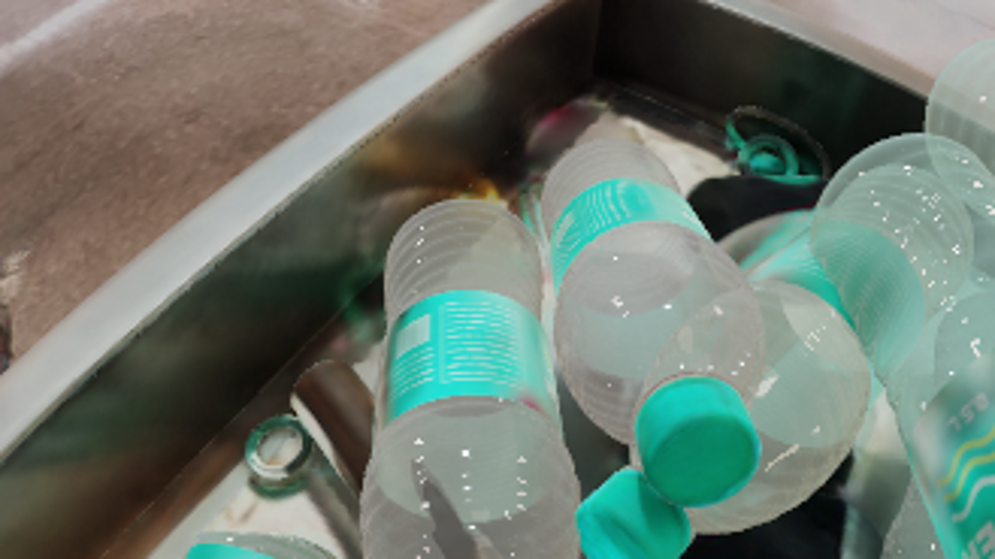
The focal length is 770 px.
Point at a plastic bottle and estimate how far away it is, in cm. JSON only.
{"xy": [654, 282], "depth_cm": 20.9}
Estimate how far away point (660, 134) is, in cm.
43.5
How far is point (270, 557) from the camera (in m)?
0.23
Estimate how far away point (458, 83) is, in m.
0.34
